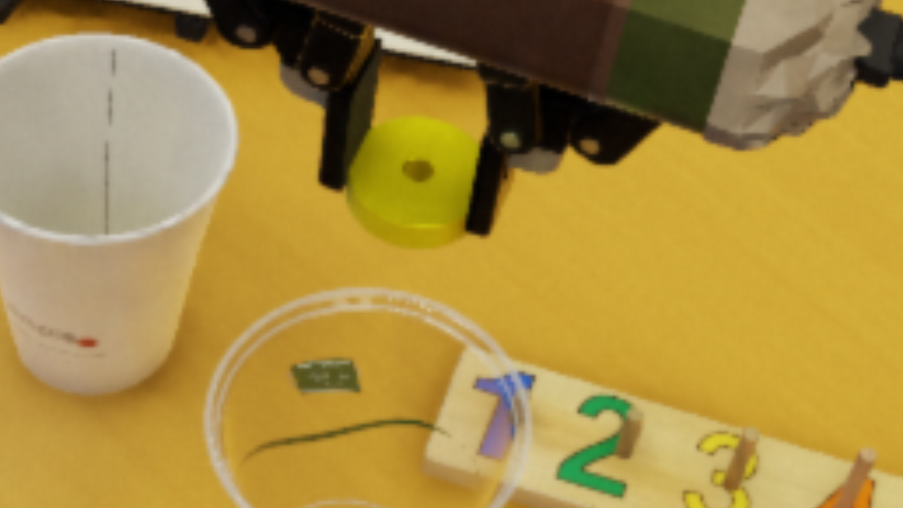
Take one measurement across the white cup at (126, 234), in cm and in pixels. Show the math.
Actual span ≈ 11.7 cm
Edges: (55, 39), (169, 350)
Apparent span = √((169 - 55)² + (350 - 39)²) = 331 px
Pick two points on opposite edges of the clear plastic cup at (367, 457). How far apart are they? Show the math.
Actual span ≈ 9.1 cm
Edges: (210, 457), (527, 457)
Apparent span = 527 - 210 = 317 px
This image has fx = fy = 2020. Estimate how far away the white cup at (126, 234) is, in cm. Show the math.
Depth = focal length · actual span / apparent span = 2020 · 11.7 / 331 = 71.4 cm
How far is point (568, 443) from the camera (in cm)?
71.6
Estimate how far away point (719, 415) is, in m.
0.752
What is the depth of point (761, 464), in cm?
72.7
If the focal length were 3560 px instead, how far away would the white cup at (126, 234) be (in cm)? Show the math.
Depth = focal length · actual span / apparent span = 3560 · 11.7 / 331 = 125.8 cm
